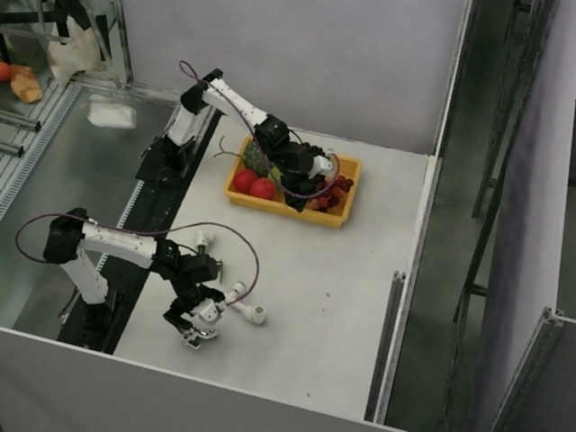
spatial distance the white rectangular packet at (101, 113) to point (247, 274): 0.8m.
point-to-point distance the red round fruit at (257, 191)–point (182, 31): 0.6m.
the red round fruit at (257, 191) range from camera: 2.6m.
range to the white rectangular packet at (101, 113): 2.9m.
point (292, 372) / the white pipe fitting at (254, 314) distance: 0.2m.
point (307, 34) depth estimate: 2.7m.
